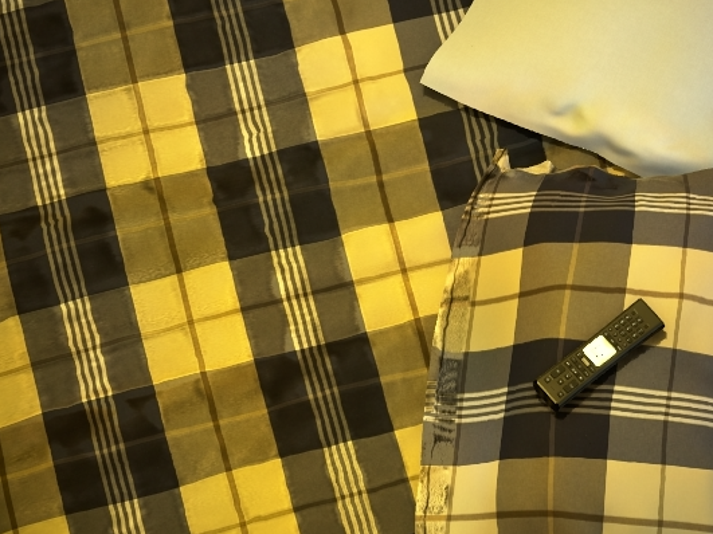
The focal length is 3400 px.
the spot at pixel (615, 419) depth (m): 4.5
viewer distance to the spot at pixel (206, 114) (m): 4.9
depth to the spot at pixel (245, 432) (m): 4.6
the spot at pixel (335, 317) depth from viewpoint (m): 4.7
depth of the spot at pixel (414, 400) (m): 4.7
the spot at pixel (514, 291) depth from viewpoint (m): 4.6
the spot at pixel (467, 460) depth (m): 4.5
